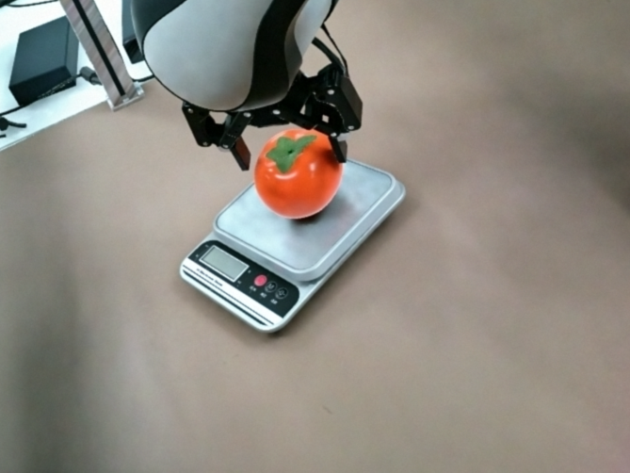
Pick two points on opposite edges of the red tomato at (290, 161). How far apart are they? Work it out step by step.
Actual span ≈ 8.6 cm
Edges: (275, 134), (318, 211)
Span in the image = sqrt((318 - 275)^2 + (211 - 134)^2) = 88 px
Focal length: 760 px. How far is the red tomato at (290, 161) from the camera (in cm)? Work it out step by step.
Distance from the camera = focal length * actual span / span in the image = 760 * 8.6 / 88 = 74.3 cm
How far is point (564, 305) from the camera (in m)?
0.62
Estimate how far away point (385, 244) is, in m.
0.73
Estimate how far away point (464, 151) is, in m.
0.79
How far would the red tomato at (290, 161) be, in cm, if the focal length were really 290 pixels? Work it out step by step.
Distance from the camera = focal length * actual span / span in the image = 290 * 8.6 / 88 = 28.3 cm
